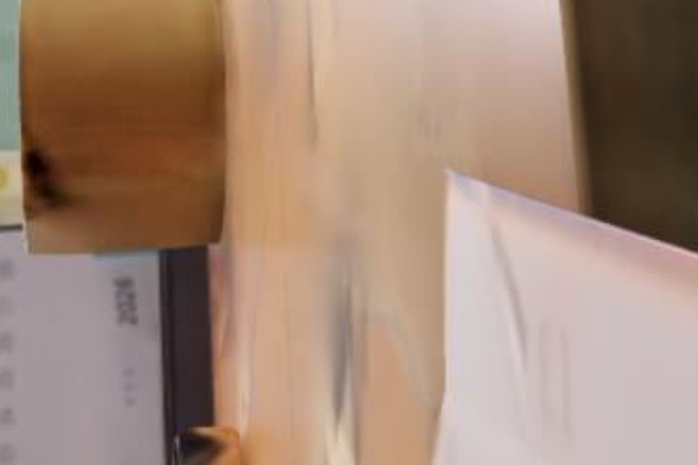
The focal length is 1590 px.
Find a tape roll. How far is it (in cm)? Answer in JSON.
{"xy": [131, 146], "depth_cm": 51.6}
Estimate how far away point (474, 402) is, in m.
0.181
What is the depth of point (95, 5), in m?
0.525
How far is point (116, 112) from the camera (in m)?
0.513
